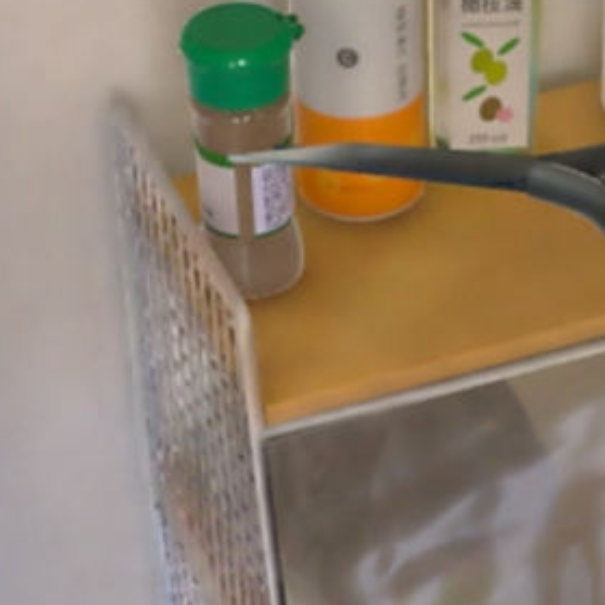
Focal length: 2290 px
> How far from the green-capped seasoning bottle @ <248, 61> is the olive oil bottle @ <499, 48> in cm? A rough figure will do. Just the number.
12
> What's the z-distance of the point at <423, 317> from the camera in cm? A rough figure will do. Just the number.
86
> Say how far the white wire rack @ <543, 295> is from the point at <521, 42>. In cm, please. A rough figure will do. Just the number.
10
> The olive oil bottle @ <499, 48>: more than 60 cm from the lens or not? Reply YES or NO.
YES
